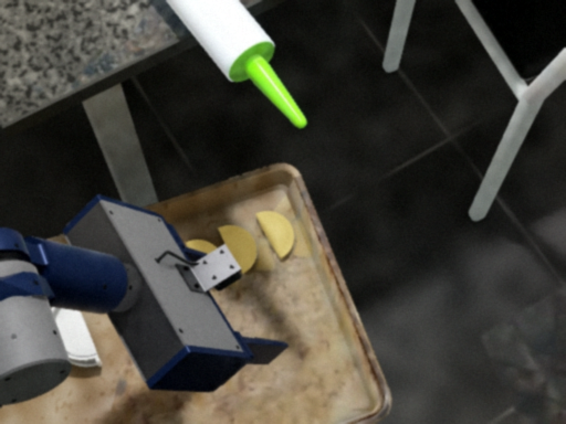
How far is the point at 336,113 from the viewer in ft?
5.180

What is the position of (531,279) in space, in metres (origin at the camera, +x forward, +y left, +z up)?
(1.465, -0.383, -0.105)

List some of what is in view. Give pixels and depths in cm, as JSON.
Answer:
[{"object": "white cylinder", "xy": [238, 35], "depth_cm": 75.9}, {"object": "finished raw pastry", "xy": [275, 221], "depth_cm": 102.7}]

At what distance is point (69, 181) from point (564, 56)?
2.744 ft

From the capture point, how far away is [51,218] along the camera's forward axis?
1.509 meters

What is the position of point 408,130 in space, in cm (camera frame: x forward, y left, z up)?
(156.5, -20.7, 13.4)

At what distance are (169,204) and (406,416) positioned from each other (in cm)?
56.5

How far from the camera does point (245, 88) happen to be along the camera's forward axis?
1597 millimetres

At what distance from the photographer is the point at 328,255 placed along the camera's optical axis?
3.267ft

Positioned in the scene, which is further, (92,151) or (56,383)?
(92,151)

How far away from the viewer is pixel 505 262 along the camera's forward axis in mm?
1476

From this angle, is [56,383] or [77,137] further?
[77,137]

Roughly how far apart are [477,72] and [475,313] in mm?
425

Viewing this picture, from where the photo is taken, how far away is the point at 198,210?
104.3cm

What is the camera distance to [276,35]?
5.372 ft

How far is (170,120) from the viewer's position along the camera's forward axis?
1575mm

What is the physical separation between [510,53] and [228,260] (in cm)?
57.5

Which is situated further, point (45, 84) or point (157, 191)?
point (157, 191)
